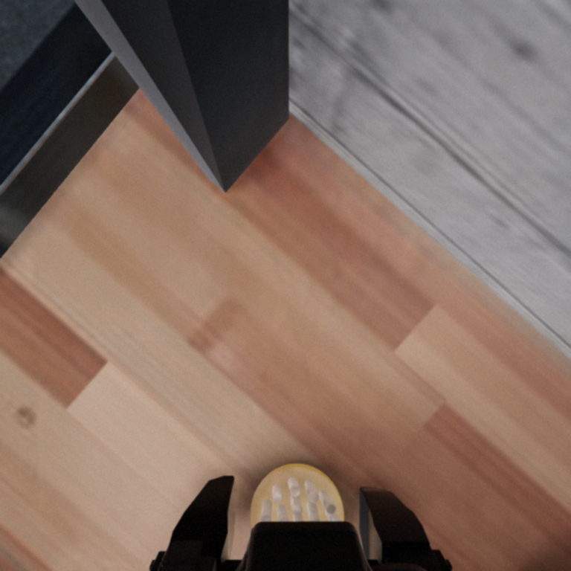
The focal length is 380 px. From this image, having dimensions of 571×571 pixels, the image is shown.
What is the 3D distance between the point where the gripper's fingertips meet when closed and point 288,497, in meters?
0.007

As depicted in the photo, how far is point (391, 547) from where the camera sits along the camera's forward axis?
12.0 centimetres

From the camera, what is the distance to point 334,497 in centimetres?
16.3

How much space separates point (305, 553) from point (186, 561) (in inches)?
1.91

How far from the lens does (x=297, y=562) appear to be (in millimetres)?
87

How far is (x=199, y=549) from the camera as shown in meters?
0.12

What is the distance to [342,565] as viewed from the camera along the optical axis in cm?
8.6

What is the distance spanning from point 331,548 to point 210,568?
0.05 m

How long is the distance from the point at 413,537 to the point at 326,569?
5.2cm

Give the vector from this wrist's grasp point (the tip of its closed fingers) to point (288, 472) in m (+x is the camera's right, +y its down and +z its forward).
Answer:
(-0.004, -0.015, 0.000)

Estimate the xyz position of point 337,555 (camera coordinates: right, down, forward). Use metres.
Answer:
(0.012, 0.064, 0.089)

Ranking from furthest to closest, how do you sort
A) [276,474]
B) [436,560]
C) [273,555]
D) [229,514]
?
[276,474], [229,514], [436,560], [273,555]

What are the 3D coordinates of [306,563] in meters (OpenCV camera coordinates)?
(0.005, 0.064, 0.087)

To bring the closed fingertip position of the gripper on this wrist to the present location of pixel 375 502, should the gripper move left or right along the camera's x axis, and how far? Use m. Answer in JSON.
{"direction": "right", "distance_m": 0.029}

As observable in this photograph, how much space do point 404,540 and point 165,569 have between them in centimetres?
7.5

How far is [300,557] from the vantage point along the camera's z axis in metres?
0.09

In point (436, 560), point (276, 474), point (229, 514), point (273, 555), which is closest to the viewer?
point (273, 555)

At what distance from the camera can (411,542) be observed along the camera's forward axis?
0.12 meters

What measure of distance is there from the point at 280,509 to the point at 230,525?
21mm

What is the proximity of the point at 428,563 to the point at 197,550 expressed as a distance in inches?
2.82

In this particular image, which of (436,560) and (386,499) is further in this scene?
(386,499)

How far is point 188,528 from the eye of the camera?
130 millimetres

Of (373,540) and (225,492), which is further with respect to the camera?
(225,492)

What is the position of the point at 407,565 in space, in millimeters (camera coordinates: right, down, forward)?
(35, 80, 109)

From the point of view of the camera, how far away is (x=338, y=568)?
8.5 centimetres

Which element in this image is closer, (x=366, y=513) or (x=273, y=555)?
(x=273, y=555)
